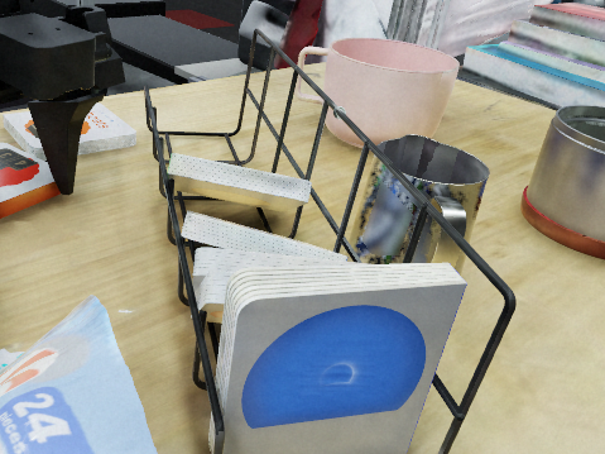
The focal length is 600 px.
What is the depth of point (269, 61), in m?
0.498
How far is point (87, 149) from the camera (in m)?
0.536
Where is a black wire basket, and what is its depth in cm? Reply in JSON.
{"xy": [503, 286], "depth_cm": 21.4}
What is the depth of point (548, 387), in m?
0.327
